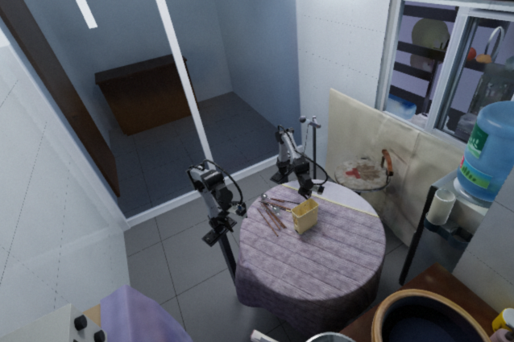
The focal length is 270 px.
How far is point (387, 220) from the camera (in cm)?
236.9
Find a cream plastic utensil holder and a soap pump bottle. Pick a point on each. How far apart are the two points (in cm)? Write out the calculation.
Cream plastic utensil holder: at (304, 215), depth ≈ 147.0 cm
Soap pump bottle: at (501, 338), depth ≈ 99.9 cm
Gap across the image ≈ 74.7 cm
Depth gap = 147.0 - 99.9 = 47.1 cm
Distance = sqrt(gap across the image^2 + depth gap^2) = sqrt(74.7^2 + 47.1^2) = 88.3 cm
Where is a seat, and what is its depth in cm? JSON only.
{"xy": [356, 180], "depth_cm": 200.0}
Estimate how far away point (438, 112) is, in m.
1.647
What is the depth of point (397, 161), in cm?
203.0
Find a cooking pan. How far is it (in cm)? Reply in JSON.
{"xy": [263, 339], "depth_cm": 106.8}
